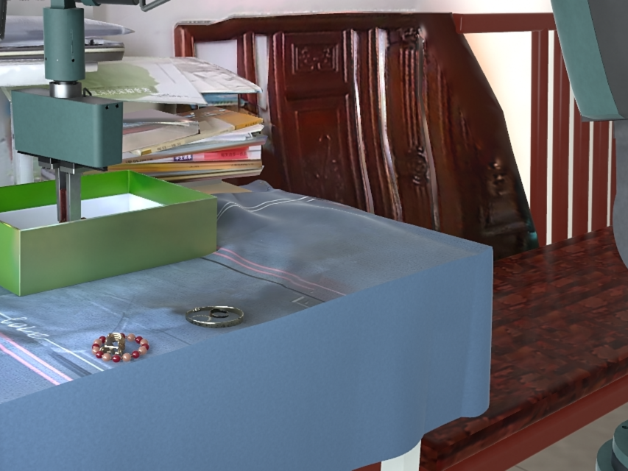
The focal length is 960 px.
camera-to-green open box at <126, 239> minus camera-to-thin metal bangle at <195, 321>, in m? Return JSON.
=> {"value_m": 0.16}
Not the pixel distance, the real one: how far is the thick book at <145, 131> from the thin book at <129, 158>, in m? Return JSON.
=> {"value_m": 0.05}
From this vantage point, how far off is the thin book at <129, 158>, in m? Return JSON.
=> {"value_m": 1.39}
